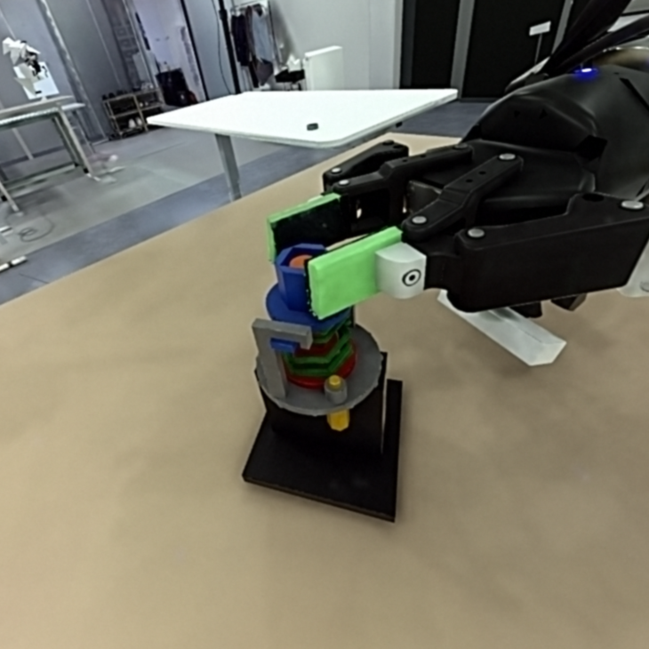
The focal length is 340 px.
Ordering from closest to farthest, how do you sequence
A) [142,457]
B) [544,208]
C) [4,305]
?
[544,208] → [142,457] → [4,305]

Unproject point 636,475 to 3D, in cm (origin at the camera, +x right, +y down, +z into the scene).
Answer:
(15.4, 7.2, 20.7)

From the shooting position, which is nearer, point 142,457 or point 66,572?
point 66,572

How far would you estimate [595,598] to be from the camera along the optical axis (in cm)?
17.2

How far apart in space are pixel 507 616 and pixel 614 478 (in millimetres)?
91

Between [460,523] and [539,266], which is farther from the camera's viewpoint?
[460,523]

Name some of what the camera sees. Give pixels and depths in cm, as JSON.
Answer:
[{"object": "spring", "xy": [303, 360], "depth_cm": 15.9}]

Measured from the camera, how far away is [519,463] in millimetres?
212

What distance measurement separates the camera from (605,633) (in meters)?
0.165

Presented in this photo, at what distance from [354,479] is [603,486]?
0.123 m

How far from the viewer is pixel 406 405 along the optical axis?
0.790 feet

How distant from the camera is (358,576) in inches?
6.97

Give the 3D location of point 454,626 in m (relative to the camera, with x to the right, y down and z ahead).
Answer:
(0.050, 0.121, 0.165)

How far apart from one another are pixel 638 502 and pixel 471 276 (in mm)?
163

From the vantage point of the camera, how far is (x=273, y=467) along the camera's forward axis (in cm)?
20.5

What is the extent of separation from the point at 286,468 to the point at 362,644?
0.077m

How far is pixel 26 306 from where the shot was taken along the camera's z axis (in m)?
0.356

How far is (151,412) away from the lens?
0.804 feet
